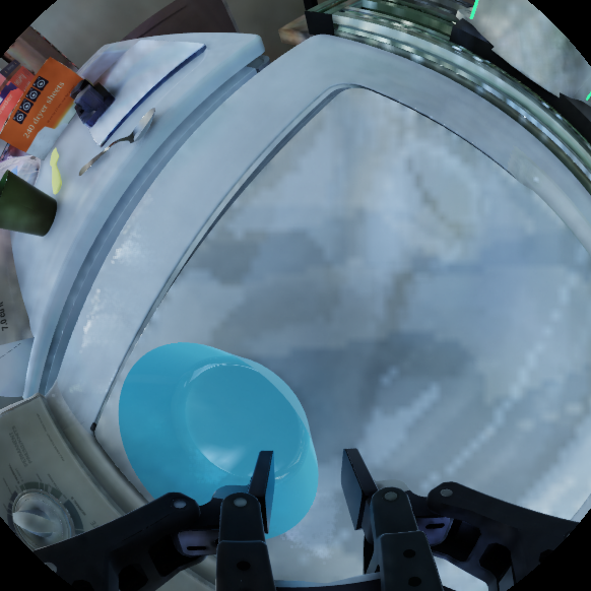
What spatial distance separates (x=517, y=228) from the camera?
5.17 inches

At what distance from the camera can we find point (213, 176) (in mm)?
181

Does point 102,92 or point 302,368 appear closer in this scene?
point 302,368

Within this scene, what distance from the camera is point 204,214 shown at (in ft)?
0.59

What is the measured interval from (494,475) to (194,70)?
0.49 m

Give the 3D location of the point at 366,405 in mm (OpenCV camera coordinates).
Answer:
(41, 65, 137)

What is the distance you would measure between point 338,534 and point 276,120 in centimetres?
32.8

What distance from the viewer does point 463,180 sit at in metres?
0.14

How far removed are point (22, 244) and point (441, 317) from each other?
0.58m

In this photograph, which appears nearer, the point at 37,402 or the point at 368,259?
the point at 368,259

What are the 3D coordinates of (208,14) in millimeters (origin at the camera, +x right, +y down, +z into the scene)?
(-380, -1232, 580)

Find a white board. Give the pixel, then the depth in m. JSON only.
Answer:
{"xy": [136, 81], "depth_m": 0.225}

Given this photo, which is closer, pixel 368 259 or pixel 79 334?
pixel 368 259

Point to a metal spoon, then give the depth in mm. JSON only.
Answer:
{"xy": [140, 126], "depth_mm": 205}

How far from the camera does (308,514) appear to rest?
0.440 ft

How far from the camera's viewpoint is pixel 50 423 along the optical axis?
0.16 meters

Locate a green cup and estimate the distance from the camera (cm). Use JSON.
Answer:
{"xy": [28, 213], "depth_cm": 18.5}

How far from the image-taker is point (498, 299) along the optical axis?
12.8 centimetres

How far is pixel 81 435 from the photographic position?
0.595ft

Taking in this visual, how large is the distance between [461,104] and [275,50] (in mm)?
1502
